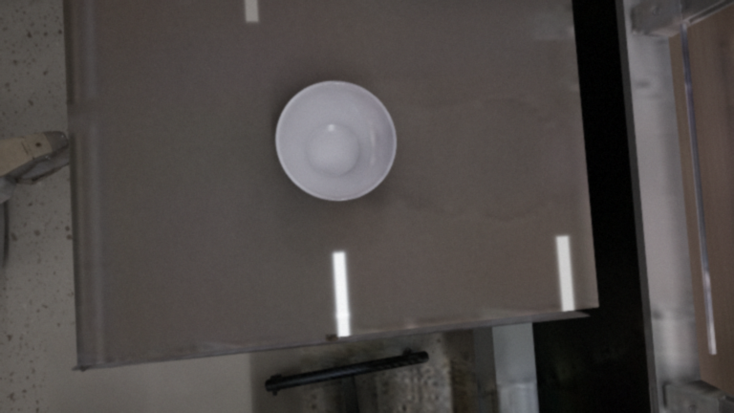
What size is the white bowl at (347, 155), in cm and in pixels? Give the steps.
Physical span ≈ 12.9 cm
Edges: (293, 97), (379, 183)
Span in pixels = √((379 − 293)² + (183 − 97)²) = 122 px
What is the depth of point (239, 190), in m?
0.502
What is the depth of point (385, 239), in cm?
52.7
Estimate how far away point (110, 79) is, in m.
0.484
